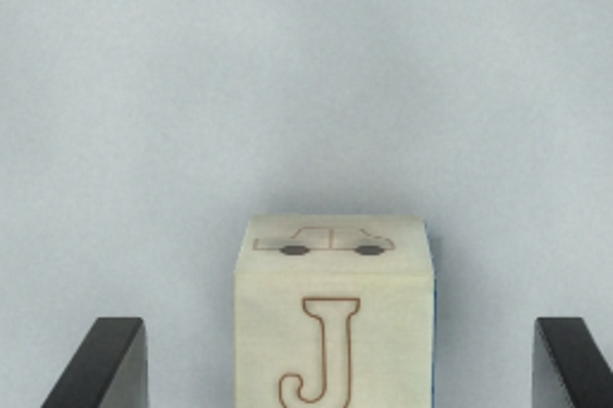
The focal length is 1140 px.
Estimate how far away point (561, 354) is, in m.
0.15
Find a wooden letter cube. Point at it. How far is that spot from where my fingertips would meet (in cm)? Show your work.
Where the fingertips would meet: pixel (341, 371), depth ≈ 16.9 cm
Wooden letter cube: pixel (354, 277), depth ≈ 16.5 cm
Ahead = object depth - fingertip depth = 16.5 - 16.9 = -0.4 cm
Right of the fingertips ≈ 0.2 cm
Down from the fingertips ≈ -1.4 cm
Distance = √(ahead² + right² + down²) = √((-0.4)² + 0.2² + (-1.4)²) = 1.5 cm
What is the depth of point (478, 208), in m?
0.20
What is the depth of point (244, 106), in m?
0.19
